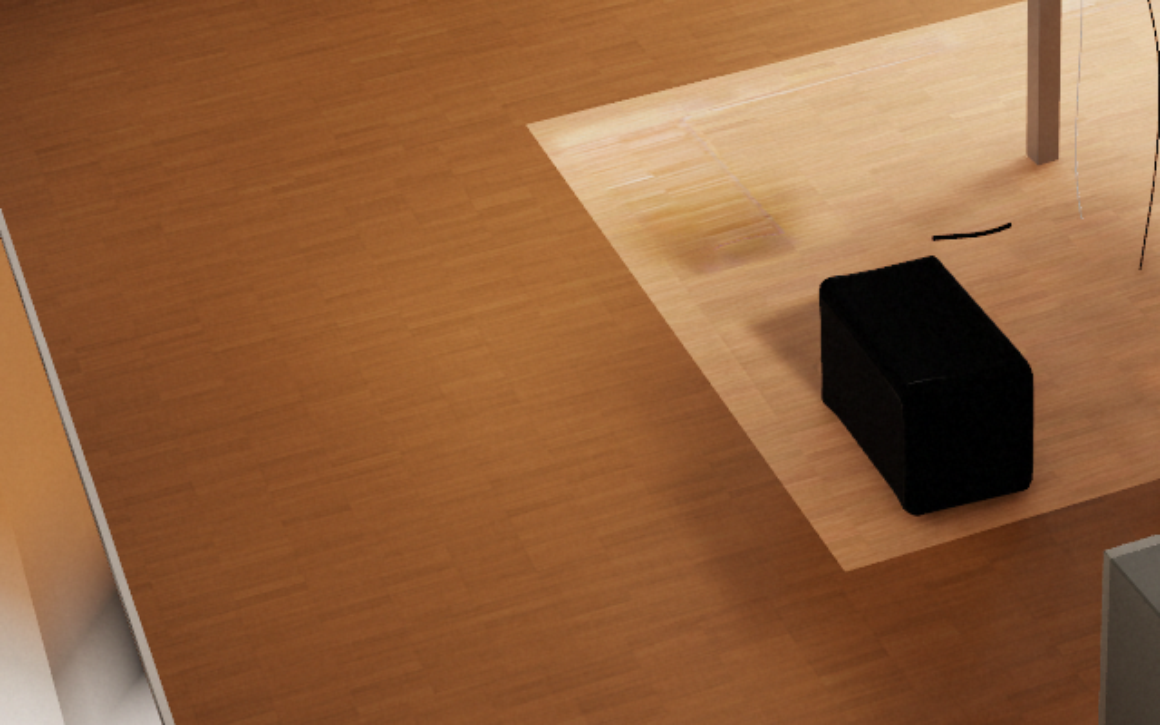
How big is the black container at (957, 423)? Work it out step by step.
True size ≈ 45.3 cm
Edges: (901, 262), (952, 507)
Apparent size = √((952 - 901)² + (507 - 262)²) = 250 px
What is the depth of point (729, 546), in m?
4.470
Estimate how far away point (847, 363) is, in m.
4.590
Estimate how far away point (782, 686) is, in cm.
417.1
